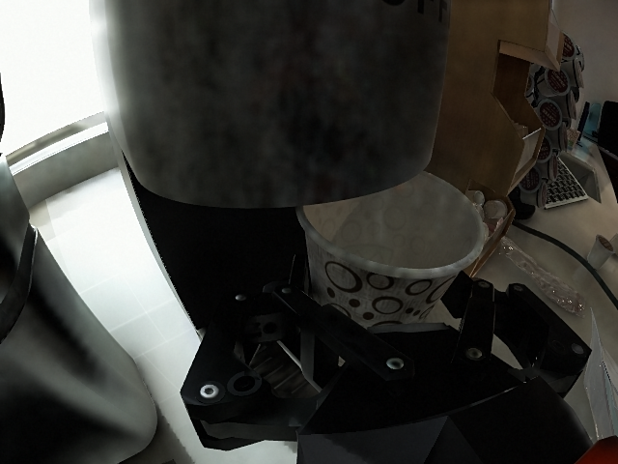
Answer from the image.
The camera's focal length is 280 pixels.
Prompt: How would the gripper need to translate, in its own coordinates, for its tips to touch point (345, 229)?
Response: Left 1.5cm, up 1.8cm, forward 1.2cm.

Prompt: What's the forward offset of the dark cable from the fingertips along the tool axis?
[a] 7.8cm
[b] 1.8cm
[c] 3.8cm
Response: a

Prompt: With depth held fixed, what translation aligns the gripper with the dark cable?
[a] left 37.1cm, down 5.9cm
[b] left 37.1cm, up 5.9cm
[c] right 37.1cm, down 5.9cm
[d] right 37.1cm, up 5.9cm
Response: c

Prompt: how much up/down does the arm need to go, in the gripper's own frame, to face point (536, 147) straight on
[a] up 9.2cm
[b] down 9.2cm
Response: a

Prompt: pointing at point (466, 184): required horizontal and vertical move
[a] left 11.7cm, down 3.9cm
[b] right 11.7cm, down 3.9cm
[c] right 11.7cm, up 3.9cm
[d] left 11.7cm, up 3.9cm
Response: c

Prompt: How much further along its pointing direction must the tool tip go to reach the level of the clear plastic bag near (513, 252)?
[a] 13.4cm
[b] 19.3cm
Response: a

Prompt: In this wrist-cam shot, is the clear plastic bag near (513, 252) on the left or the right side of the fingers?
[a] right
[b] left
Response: a

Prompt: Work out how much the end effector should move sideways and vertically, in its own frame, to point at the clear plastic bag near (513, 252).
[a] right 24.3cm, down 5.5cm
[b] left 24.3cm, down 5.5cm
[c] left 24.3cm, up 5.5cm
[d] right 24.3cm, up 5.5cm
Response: a

